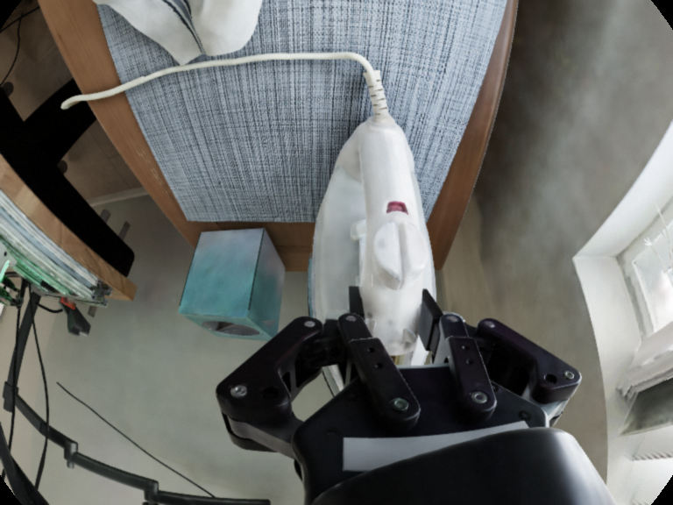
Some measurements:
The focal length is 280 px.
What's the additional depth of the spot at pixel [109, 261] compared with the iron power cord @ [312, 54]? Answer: 189 mm.
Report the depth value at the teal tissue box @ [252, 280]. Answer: 331 mm.
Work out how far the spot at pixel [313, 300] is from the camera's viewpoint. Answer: 218 mm.
